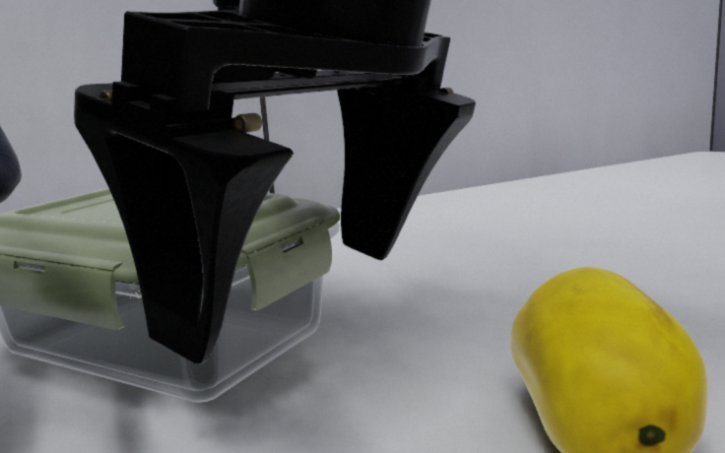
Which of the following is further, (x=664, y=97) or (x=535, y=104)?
(x=664, y=97)

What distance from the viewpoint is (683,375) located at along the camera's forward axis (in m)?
0.161

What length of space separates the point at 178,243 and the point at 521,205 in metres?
0.365

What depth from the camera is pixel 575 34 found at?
60.5cm

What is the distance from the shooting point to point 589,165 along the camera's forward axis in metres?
0.642

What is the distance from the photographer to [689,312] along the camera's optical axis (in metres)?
0.285

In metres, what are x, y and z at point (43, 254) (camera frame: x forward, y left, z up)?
(0.228, 0.109, -0.010)

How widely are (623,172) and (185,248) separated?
0.514m

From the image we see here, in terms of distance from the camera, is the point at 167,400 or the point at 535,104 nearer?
the point at 167,400

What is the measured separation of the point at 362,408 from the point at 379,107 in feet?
0.377

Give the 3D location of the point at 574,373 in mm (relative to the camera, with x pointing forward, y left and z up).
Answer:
(167, -53, -37)

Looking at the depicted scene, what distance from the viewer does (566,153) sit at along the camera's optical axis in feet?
2.059

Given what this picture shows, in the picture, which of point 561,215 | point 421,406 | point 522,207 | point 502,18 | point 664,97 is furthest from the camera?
point 664,97

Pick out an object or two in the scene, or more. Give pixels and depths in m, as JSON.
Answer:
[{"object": "yellow fruit", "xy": [612, 391], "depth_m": 0.161}]

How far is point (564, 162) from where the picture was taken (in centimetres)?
62.9

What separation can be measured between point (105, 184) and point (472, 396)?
34.3 centimetres

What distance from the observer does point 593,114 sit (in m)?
0.632

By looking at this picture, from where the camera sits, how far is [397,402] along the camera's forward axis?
22.6cm
